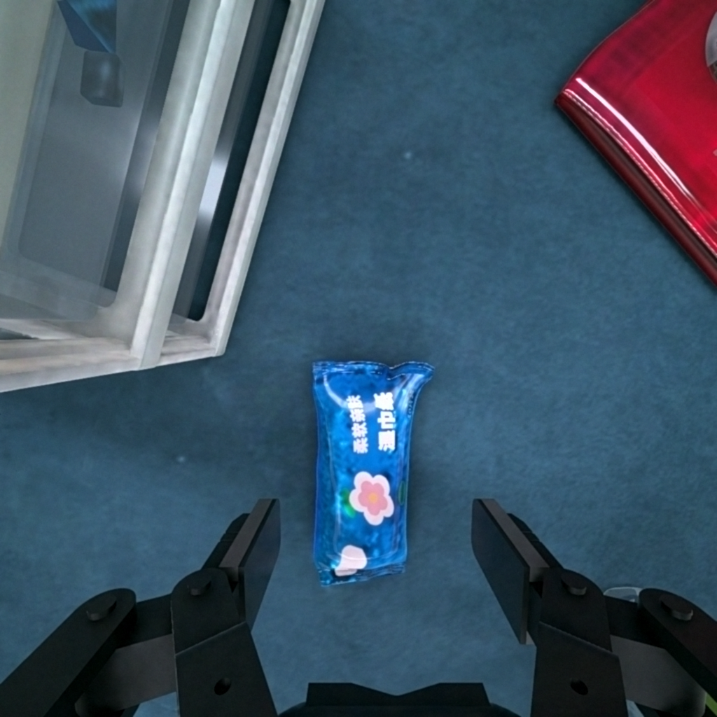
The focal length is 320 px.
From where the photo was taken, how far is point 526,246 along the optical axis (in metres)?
0.184

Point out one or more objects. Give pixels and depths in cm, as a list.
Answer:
- blue wet wipes pack (363, 391): 16.4 cm

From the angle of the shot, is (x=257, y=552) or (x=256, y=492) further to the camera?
(x=256, y=492)

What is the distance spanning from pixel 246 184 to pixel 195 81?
0.060 metres

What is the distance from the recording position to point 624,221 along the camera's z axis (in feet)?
0.600

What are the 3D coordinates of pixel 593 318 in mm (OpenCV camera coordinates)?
(137, -23, 188)

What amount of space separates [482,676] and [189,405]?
25.4cm

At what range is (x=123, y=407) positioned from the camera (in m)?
0.192

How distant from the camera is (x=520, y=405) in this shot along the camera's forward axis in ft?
0.631

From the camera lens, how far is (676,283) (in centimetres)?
18.6

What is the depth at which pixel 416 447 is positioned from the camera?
195 mm

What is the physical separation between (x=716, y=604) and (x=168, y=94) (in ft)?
1.300

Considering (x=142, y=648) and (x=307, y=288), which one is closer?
(x=142, y=648)

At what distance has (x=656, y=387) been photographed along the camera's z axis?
0.192 m

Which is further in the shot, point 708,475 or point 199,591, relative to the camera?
point 708,475

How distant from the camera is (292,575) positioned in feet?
0.663

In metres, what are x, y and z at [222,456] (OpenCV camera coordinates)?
(-0.082, 0.059, 0.195)
